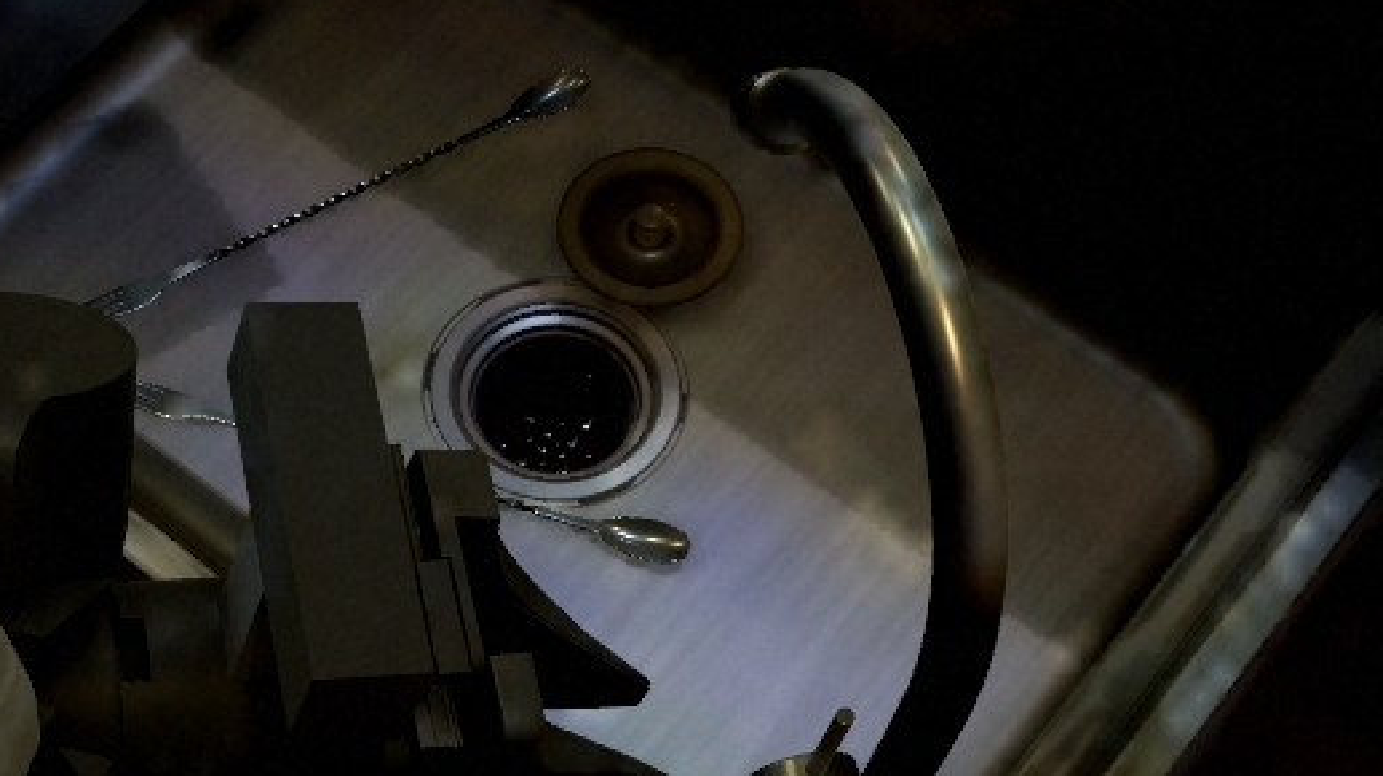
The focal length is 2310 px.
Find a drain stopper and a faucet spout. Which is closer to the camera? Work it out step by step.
Drain stopper: pixel (654, 244), depth ≈ 101.1 cm
Faucet spout: pixel (959, 410), depth ≈ 47.2 cm
Comparison: 47.2 < 101.1
Closer to the camera: faucet spout
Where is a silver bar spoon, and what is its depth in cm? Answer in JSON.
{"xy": [549, 100], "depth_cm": 104.9}
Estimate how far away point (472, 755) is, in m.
0.54
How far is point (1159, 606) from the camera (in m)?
0.76
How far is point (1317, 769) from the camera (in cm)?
73.1
